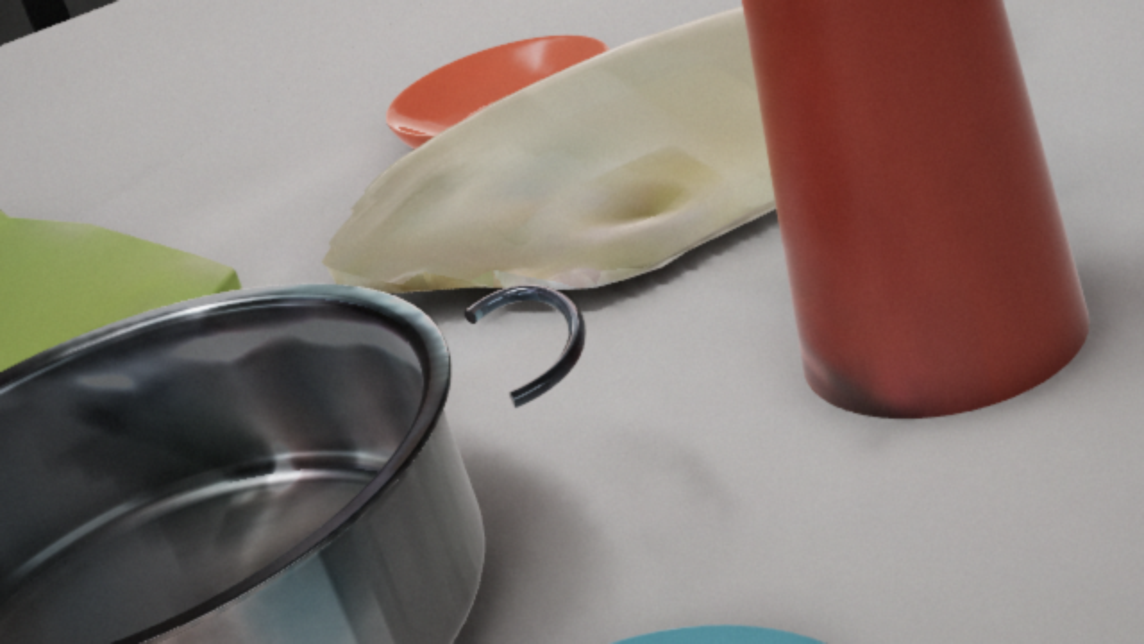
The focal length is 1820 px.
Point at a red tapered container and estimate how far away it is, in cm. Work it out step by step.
Pixel: (921, 151)
Endpoints: (777, 219), (1051, 173)
Apparent size = √((1051 − 777)² + (219 − 173)²) = 278 px
True size ≈ 3.9 cm
Distance = focal length × true size / apparent size = 1820 × 3.9 / 278 = 25.5 cm
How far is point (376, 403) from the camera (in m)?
0.283
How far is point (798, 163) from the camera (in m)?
0.256
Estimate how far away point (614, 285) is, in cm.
33.0
